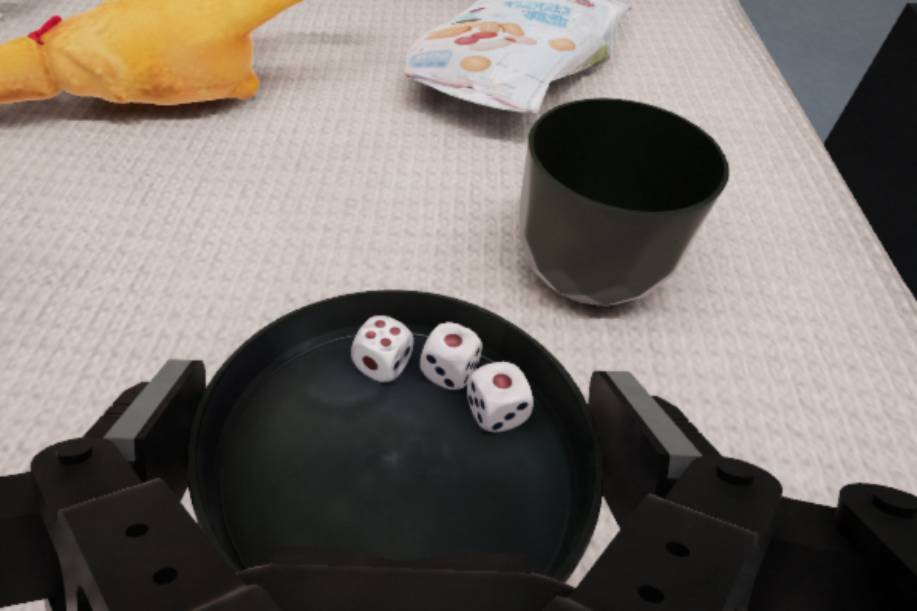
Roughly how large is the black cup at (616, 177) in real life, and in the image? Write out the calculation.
Actual span ≈ 8.9 cm
Opposite edges: (552, 289), (657, 107)
Span in the image = √((657 - 552)² + (289 - 107)²) = 210 px
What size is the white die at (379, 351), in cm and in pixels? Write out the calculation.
Actual span ≈ 1.5 cm
Opposite edges: (368, 375), (395, 320)
Span in the image = √((395 - 368)² + (375 - 320)²) = 61 px
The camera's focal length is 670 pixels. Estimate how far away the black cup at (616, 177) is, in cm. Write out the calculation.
Distance from the camera = focal length · actual span / span in the image = 670 · 8.9 / 210 = 28.4 cm
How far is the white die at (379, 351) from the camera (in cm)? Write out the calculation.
Distance from the camera = focal length · actual span / span in the image = 670 · 1.5 / 61 = 16.5 cm
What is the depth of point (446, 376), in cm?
15.4
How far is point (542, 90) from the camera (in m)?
0.366
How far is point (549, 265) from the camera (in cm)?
27.6
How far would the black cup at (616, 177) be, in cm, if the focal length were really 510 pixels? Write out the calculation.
Distance from the camera = focal length · actual span / span in the image = 510 · 8.9 / 210 = 21.6 cm
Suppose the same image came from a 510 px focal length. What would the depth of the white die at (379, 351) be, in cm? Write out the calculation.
Distance from the camera = focal length · actual span / span in the image = 510 · 1.5 / 61 = 12.5 cm
